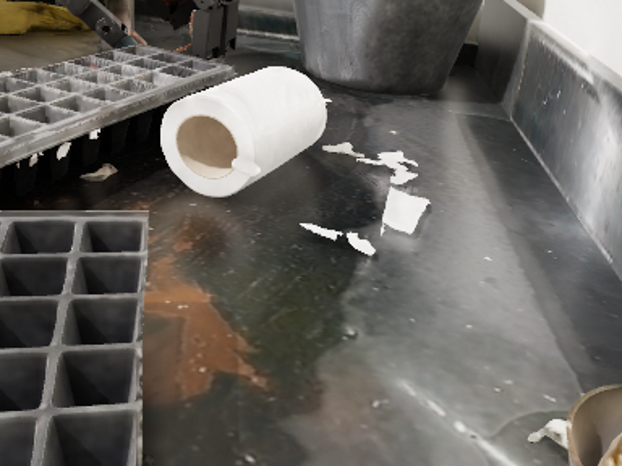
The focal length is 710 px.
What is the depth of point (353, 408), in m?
0.279
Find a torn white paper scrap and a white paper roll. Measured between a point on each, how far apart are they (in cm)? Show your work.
Torn white paper scrap: pixel (408, 216), depth ~ 44.0 cm
White paper roll: pixel (284, 115), depth ~ 44.2 cm
Gap across the image ~ 10.0 cm
Depth gap = 44.2 - 44.0 = 0.2 cm
Distance = sqrt(gap across the image**2 + depth gap**2) = sqrt(10.0**2 + 0.2**2) = 10.0 cm
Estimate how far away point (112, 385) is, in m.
0.227
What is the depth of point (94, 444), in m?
0.204
